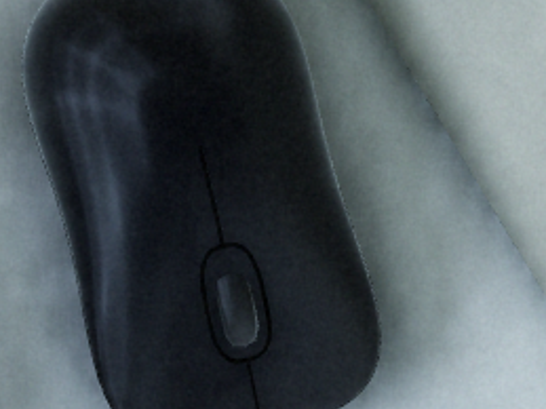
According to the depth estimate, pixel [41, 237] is 0.17 meters from the camera.
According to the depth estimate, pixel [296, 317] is 0.15 meters from the camera.
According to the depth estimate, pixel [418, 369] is 0.18 meters from the camera.
